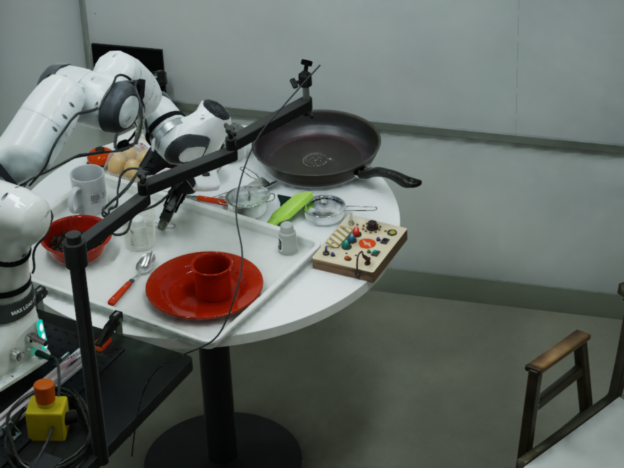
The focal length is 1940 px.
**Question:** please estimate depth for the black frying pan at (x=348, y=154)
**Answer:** Approx. 4.73 m

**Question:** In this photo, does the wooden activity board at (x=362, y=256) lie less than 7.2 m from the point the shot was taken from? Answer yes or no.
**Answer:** Yes

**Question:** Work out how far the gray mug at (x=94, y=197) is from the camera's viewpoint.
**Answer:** Approx. 4.52 m

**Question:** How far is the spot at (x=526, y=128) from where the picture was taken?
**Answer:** Approx. 5.11 m

